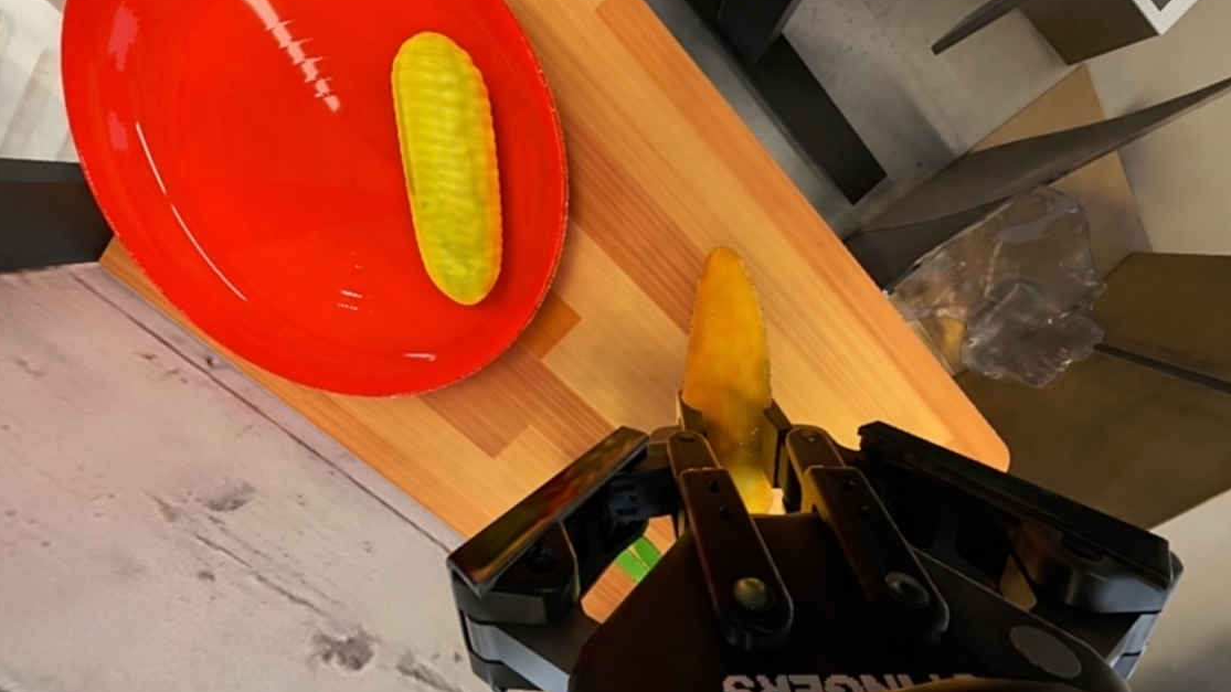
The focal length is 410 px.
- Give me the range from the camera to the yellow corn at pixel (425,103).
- ~5.3 in
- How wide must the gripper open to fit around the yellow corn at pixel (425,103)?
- ~1.2 in
